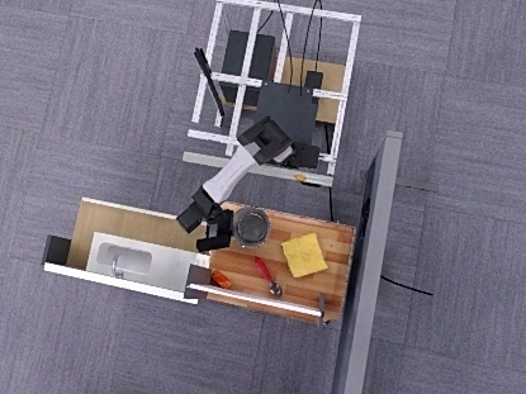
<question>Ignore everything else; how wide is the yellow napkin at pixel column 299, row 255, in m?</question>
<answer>0.11</answer>
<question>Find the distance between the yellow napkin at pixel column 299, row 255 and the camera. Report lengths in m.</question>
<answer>2.40</answer>
